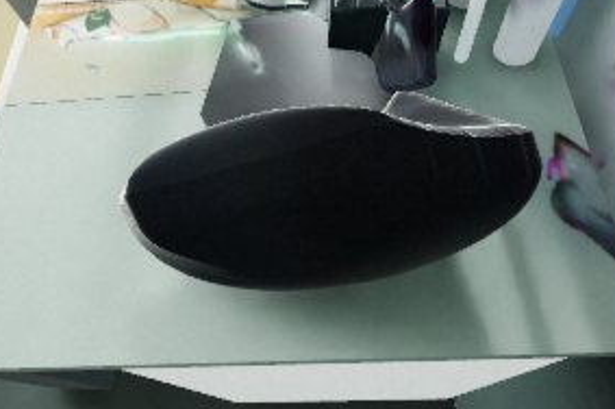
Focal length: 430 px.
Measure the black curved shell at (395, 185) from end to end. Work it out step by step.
Real size ≈ 30.6 cm
Edge pixels: (128, 224), (543, 165)
Apparent size = √((543 − 128)² + (224 − 165)²) = 419 px
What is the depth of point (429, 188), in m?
0.258
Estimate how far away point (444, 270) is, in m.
0.425
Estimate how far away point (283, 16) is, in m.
0.554
